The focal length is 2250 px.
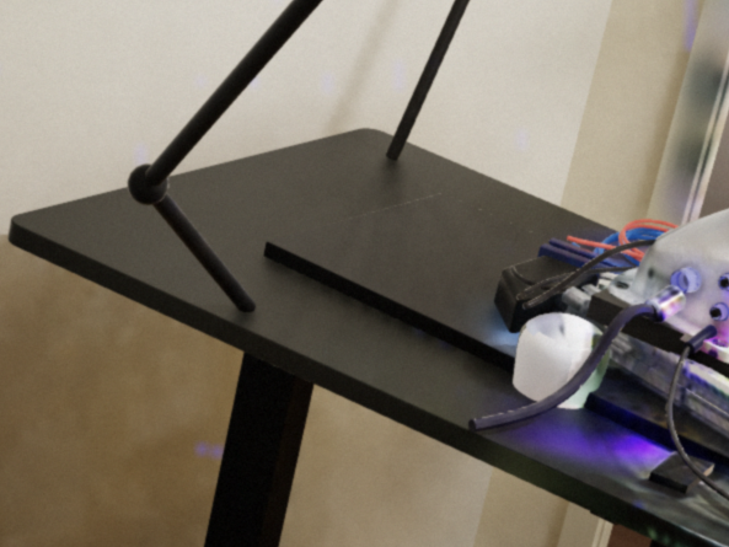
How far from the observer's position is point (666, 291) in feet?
6.72

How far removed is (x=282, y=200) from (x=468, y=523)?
1.03 metres

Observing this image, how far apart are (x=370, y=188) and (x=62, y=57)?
389mm

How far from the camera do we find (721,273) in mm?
2047

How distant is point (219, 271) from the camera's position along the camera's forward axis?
6.541 feet

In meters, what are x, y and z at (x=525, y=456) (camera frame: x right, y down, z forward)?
(0.138, 0.157, 1.924)

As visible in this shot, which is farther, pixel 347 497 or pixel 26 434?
pixel 347 497

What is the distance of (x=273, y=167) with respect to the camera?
249.2 centimetres

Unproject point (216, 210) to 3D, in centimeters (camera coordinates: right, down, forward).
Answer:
(-15.2, -6.5, 232.7)

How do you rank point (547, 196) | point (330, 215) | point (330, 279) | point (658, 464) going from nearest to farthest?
point (658, 464) < point (330, 279) < point (330, 215) < point (547, 196)

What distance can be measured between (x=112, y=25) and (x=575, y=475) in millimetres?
752

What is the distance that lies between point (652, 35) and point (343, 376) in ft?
3.76

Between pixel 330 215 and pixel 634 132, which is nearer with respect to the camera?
pixel 330 215

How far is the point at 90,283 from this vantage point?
247.4 centimetres

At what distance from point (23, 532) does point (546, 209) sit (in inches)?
27.40

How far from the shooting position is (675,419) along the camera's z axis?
202.4 cm

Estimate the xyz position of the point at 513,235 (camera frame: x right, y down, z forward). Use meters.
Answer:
(0.158, -0.041, 2.399)

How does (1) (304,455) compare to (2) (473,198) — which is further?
(1) (304,455)

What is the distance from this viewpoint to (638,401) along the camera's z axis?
6.712ft

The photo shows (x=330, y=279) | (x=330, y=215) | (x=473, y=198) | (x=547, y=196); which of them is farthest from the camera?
(x=547, y=196)

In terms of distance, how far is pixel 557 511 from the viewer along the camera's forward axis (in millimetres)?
3218

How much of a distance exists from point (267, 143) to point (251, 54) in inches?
38.57

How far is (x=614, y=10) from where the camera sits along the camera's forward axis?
3.03 metres
